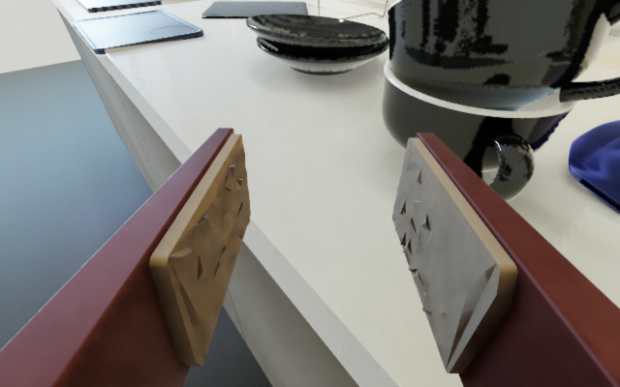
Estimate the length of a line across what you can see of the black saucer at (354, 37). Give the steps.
True size ≈ 12.7 cm
Edges: (253, 31), (381, 42)
Apparent size = √((381 - 253)² + (42 - 31)²) = 128 px
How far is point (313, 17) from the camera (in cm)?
38.4
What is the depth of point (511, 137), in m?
0.134
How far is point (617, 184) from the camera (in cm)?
18.0
